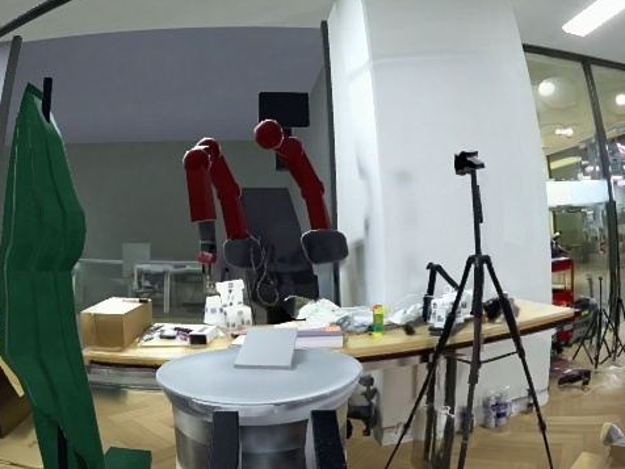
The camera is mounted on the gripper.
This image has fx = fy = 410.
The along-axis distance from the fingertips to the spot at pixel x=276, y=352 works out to 3 in.
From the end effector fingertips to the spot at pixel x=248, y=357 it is 3 in.
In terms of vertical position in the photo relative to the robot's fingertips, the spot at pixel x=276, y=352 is further up.
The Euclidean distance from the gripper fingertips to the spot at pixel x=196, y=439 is 2 in.
